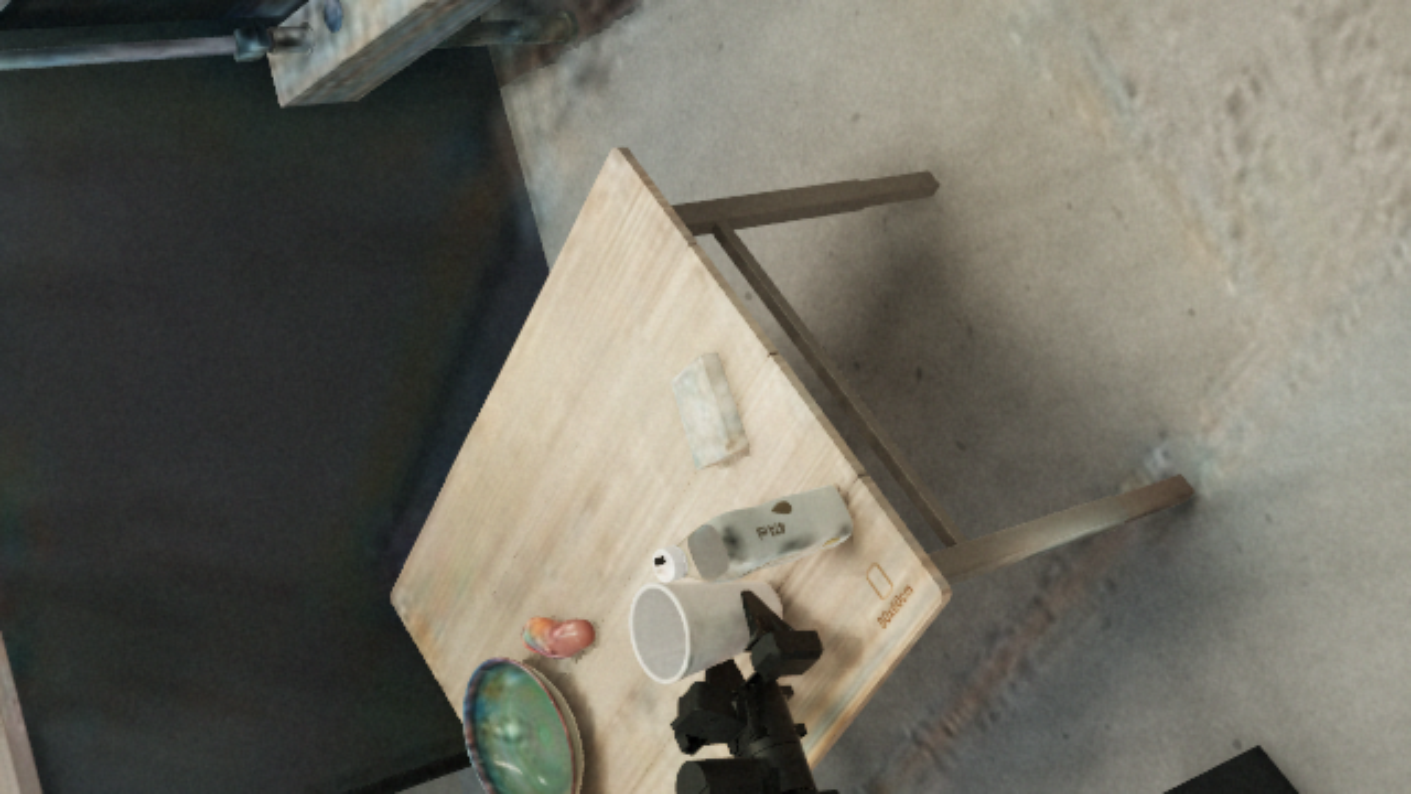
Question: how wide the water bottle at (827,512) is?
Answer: 0.2 feet

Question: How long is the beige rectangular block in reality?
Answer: 0.3 feet

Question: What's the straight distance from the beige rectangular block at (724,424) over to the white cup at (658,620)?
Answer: 0.7 feet

